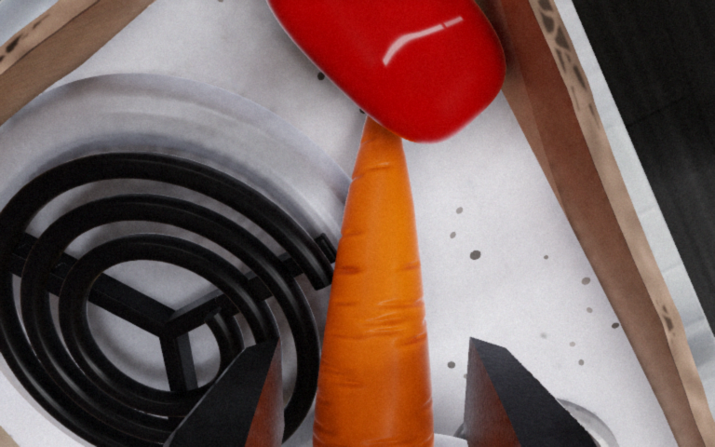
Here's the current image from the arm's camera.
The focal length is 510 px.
Distance the end effector must still advance to come level with pixel x=188, y=262? Use meters. -> 0.016
How big is the gap between the gripper tips and pixel x=29, y=287? Use meters. -> 0.096
how much do we shift the wrist sideways to center the fingers on pixel x=62, y=67
Use meters. Positive means right. -> -0.074
How should I move, left or right, to get my gripper in line with pixel x=188, y=262? -> left
For pointing straight at pixel x=188, y=262, is the needed shift up or down in the camera frame? -> up
In gripper-forward terms, how far away is pixel x=62, y=67 from the tips? Use meters. -> 0.021
